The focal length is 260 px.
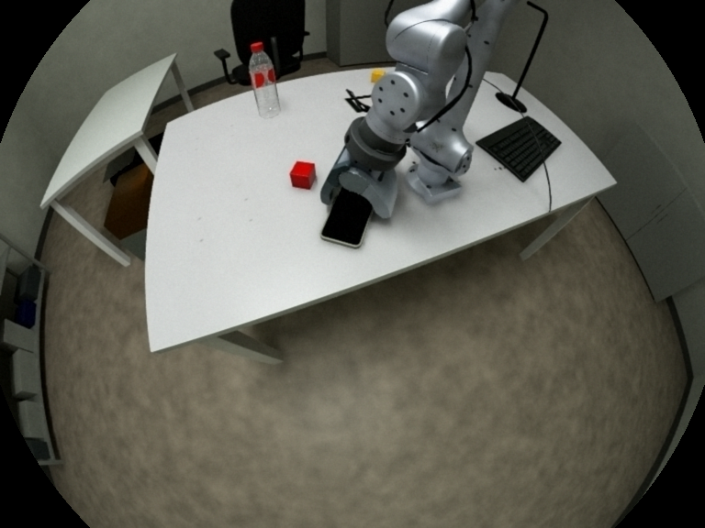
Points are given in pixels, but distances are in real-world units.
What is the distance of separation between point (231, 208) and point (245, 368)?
2.732 ft

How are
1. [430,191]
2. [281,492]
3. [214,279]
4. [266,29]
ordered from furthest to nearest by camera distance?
[266,29] > [281,492] > [430,191] > [214,279]

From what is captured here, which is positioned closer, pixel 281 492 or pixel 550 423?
pixel 281 492

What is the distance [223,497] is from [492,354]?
1475 mm

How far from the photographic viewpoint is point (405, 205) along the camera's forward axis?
490mm

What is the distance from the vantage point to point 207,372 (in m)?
0.998

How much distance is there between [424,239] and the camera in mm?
457

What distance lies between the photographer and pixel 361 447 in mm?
892

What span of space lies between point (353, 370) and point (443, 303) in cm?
53.2

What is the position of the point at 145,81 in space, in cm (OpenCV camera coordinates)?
(-132.0, -116.8, 94.9)

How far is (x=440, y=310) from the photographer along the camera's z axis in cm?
117.0

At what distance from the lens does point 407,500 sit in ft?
2.528

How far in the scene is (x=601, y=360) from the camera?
39.89 inches

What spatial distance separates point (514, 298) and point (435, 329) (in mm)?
516

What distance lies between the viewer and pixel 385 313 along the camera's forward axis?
1.160m

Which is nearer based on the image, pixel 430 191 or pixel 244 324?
pixel 244 324

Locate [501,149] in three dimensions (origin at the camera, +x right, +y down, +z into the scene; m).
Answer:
(0.419, -0.321, 0.587)
